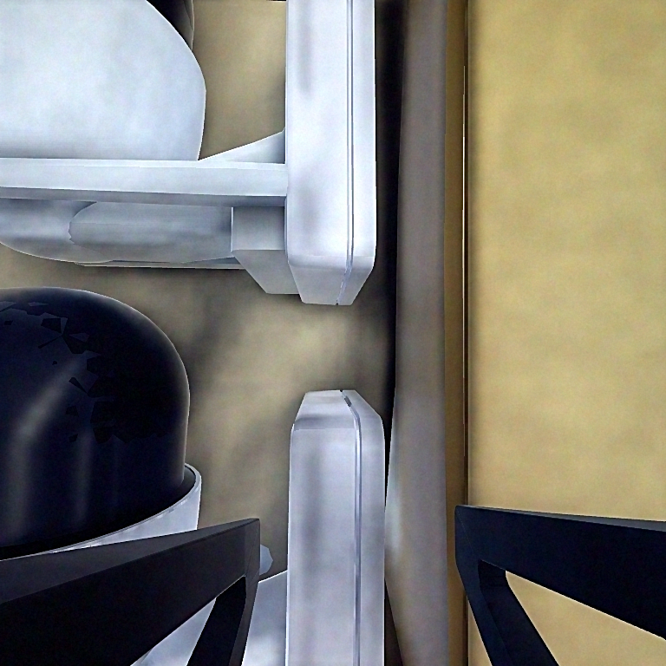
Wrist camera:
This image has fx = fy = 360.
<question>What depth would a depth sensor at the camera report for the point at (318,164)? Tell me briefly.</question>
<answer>Roughly 114 millimetres from the viewpoint.</answer>
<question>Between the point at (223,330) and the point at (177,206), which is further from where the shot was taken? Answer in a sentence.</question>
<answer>It would be the point at (223,330).</answer>
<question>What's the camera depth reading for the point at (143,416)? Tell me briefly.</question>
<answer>Roughly 134 millimetres.</answer>
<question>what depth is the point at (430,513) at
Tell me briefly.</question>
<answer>Somewhere near 132 millimetres.</answer>
